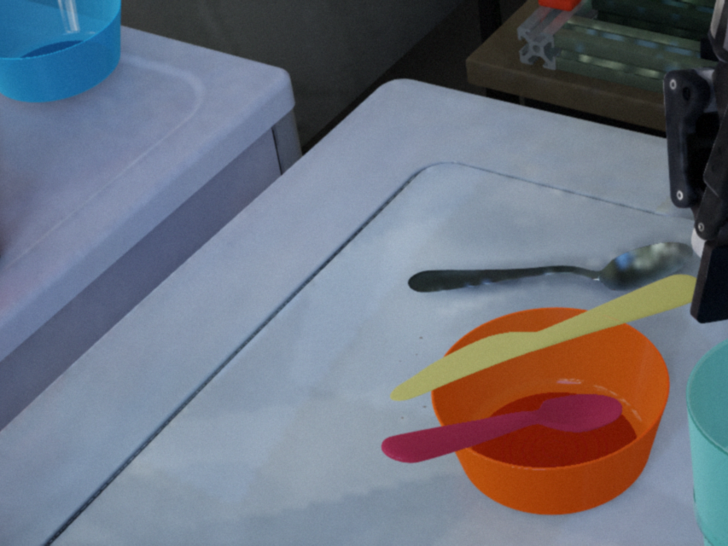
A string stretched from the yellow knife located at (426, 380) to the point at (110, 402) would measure 7.9 inches.
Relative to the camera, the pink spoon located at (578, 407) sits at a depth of 32.8 inches.
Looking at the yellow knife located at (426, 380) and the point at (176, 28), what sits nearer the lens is the yellow knife located at (426, 380).
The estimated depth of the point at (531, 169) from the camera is 40.2 inches.
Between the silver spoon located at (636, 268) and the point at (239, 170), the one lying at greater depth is the point at (239, 170).
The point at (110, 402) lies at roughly 35.4 inches from the camera.
